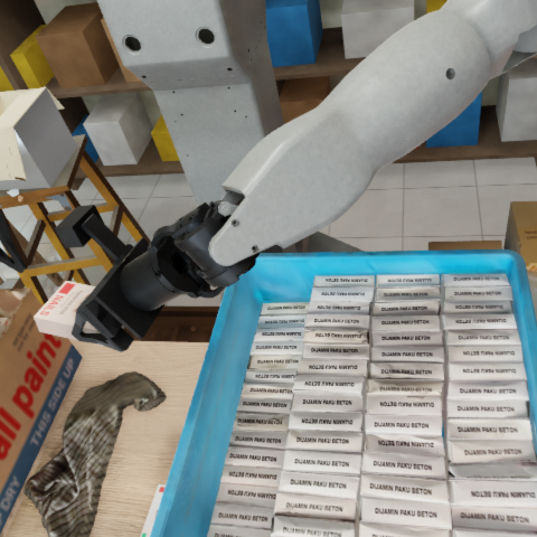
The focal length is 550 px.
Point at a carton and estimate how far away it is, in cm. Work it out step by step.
Position in the image: (33, 124)
Edge pixels: (0, 91), (11, 189)
Span in pixels = √((11 - 0)² + (189 - 91)²) = 99 px
Physical span ≈ 28.7 cm
Distance = focal length × physical span / span in pixels = 550 × 28.7 / 99 = 159.4 cm
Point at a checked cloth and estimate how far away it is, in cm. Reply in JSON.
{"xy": [86, 450], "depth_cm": 94.2}
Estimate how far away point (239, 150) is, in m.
1.03
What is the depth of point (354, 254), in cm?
82.5
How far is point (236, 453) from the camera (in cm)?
74.5
